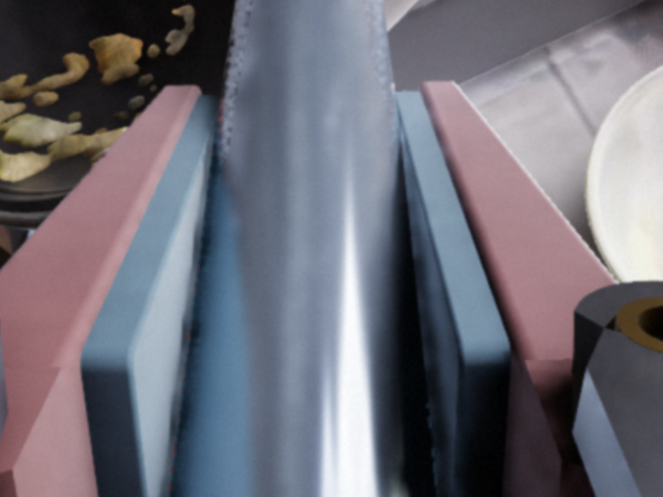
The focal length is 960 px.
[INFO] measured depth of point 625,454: 3.6 centimeters
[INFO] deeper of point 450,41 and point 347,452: point 450,41
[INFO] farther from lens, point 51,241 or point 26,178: point 26,178
